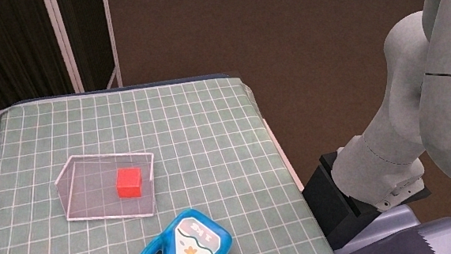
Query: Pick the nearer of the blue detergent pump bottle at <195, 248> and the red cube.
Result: The blue detergent pump bottle is nearer.
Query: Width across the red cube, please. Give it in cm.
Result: Something like 5.5 cm.
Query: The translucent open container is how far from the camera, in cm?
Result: Close to 74.1 cm.
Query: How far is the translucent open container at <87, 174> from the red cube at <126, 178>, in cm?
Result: About 12.3 cm apart.
